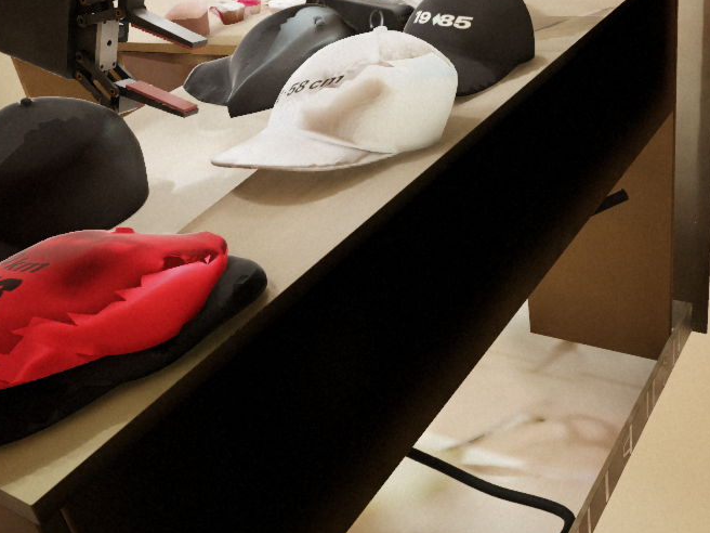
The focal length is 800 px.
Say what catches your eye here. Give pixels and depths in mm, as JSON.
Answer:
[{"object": "white cap", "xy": [338, 83], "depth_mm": 692}, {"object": "red cap", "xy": [100, 290], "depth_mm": 466}]

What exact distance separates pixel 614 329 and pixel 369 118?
1077 mm

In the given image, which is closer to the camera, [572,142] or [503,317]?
[503,317]

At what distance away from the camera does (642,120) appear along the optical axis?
3.850ft

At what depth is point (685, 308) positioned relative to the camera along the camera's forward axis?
160.3 centimetres

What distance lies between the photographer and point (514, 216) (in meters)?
0.852

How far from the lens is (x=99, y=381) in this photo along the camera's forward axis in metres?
0.468

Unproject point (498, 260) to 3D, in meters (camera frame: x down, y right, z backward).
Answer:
(-0.006, 0.150, -0.837)

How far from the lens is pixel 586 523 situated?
122.9cm

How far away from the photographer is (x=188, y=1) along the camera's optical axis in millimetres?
1232

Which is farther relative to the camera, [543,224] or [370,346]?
[543,224]

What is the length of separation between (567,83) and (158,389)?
63.9 centimetres

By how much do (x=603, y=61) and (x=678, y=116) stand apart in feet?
1.681

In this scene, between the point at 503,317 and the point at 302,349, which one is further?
the point at 503,317

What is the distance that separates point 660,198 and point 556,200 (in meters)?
0.544

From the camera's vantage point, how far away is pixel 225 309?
1.632 feet

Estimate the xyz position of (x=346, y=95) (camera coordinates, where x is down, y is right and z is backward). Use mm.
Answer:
(-147, -7, -686)

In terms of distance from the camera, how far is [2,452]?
1.455 feet
